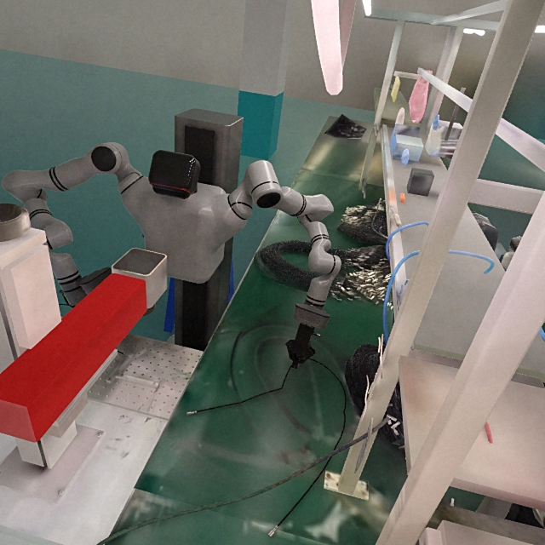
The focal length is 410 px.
What's the camera depth reading for the grey box seen at <422, 180>?
A: 74 cm
B: 144 cm
C: 282 cm
B
Find the distance between the surface at <255, 192> and the camera.
A: 106 cm
B: 192 cm
A
How far apart are the grey box seen at <422, 180> and the surface at <183, 205> in real space, point to point?
A: 24 cm
B: 86 cm
C: 46 cm
D: 162 cm
B
Tell me the distance between the camera and the surface at <227, 258>.
A: 147 cm
B: 42 cm
C: 275 cm
D: 78 cm
A
Depth of the surface at <202, 131> from the viewer?
A: 232 cm
B: 116 cm
C: 463 cm
D: 58 cm
B
What's the spatial distance between the surface at <202, 131> and the surface at <127, 208>?
A: 31 cm
B: 15 cm
A
